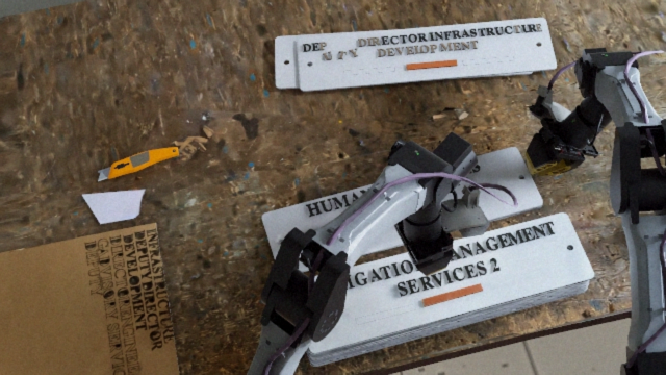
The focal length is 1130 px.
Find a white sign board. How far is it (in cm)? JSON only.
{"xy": [281, 43], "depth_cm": 213.4}
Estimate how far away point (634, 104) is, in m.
1.648
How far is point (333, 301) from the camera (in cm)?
143.0
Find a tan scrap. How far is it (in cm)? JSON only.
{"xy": [190, 149], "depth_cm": 201.3}
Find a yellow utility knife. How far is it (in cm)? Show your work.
Position in the image: (145, 161)
Opposite edges: (99, 174), (177, 149)
Apparent size = √((177 − 99)² + (174 − 149)²) = 82 px
True size ≈ 14.3 cm
Distance from the camera = focal length × true size ÷ apparent size = 1130 × 14.3 ÷ 82 = 197.1 cm
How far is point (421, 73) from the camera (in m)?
2.079
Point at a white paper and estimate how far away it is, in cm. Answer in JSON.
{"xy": [121, 206], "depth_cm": 195.2}
